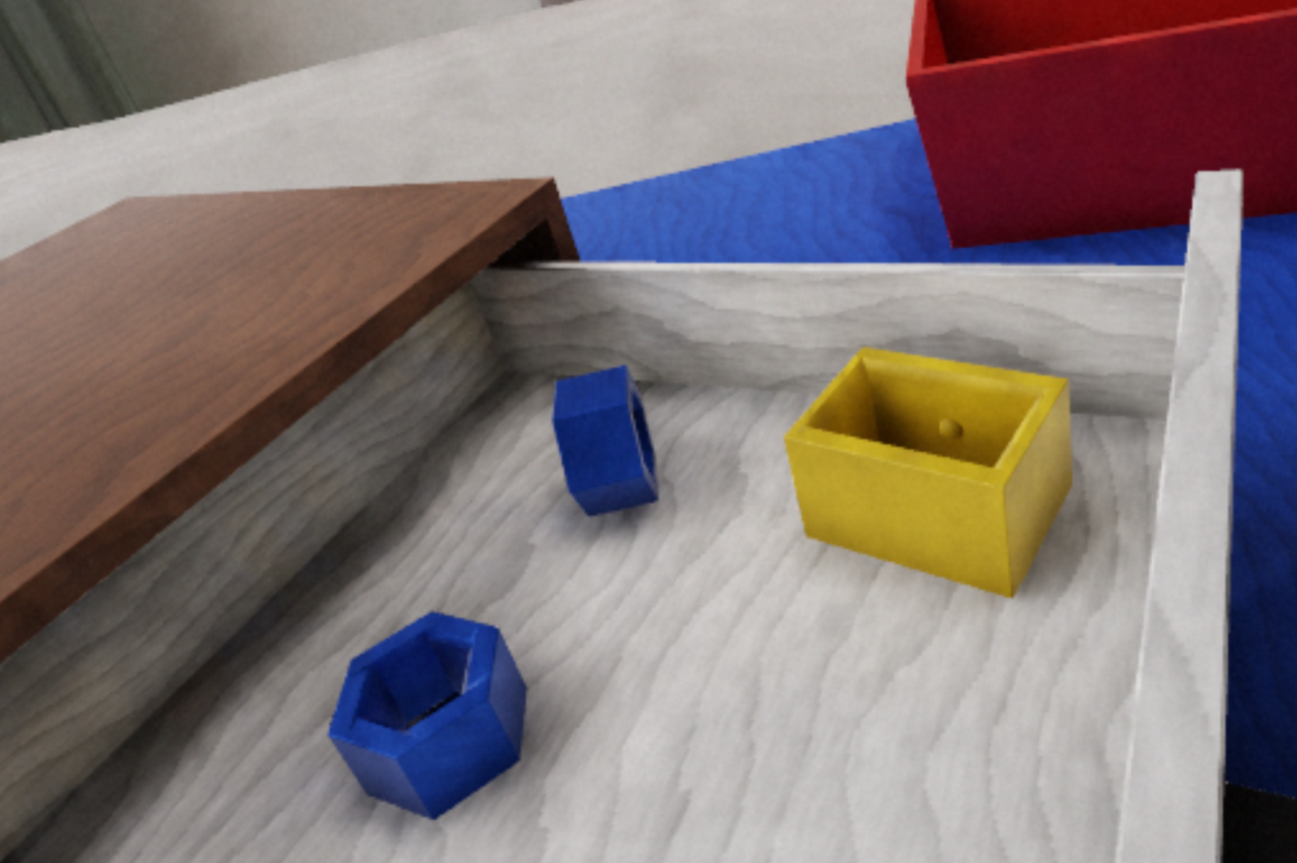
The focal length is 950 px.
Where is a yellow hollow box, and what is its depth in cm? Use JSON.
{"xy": [981, 499], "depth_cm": 11.5}
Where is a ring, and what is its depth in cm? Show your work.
Location: (379, 675)
Edges: (385, 640), (482, 786)
Apparent size = sqrt((482 - 385)**2 + (786 - 640)**2) = 175 px
Real size ~ 2.2 cm
Distance from the camera = focal length * real size / apparent size = 950 * 2.2 / 175 = 11.9 cm
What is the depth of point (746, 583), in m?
0.14
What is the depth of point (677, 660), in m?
0.13
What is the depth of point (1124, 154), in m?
0.21
